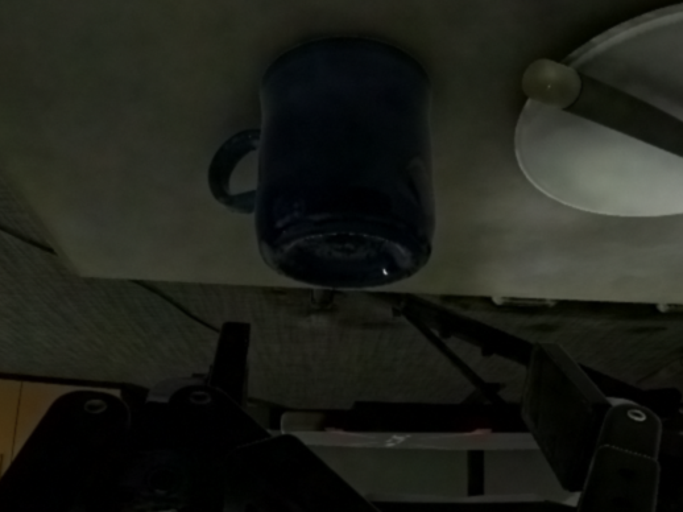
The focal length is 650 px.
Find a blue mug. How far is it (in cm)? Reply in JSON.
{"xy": [363, 214], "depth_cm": 18.1}
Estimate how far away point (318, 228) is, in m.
0.18
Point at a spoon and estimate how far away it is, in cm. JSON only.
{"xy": [551, 83], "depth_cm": 17.9}
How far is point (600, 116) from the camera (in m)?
0.19
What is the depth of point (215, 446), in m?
0.10
